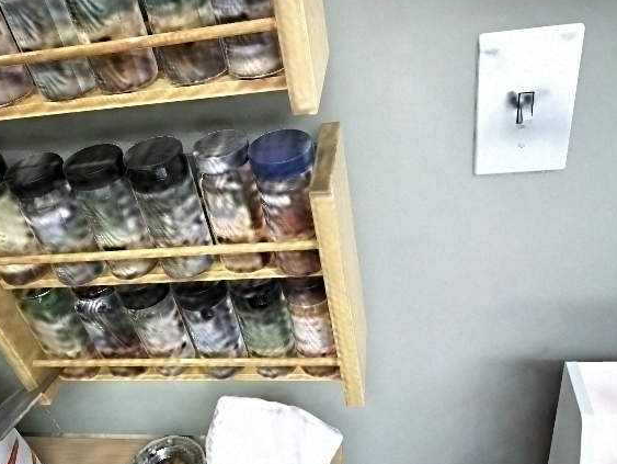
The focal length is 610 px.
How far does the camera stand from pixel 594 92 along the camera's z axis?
446 millimetres

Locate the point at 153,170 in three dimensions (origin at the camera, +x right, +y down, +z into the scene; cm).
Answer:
(-11.1, -4.4, 43.5)

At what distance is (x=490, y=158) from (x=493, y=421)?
348mm

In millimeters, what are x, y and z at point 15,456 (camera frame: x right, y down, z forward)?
(-326, 250, 663)

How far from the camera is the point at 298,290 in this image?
490 millimetres

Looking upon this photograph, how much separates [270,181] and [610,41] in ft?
0.814

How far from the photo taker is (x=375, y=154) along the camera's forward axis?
0.495 meters

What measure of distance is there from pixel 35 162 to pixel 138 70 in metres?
0.130

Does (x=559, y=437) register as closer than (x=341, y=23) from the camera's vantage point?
No

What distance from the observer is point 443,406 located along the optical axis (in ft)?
2.235

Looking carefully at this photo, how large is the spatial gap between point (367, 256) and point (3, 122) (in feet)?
1.101

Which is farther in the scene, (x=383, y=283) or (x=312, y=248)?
(x=383, y=283)

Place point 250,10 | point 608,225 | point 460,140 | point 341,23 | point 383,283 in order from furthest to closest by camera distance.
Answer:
1. point 383,283
2. point 608,225
3. point 460,140
4. point 341,23
5. point 250,10

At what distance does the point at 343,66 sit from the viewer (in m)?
0.453

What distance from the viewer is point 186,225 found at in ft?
1.525

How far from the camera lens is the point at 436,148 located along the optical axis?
0.486 m

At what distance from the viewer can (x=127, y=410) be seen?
0.756 metres

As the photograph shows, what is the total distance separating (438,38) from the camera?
0.434 metres

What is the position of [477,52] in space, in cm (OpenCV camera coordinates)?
(11.8, -12.5, 43.7)

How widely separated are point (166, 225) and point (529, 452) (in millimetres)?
518

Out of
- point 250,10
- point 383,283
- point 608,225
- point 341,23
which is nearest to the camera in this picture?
point 250,10
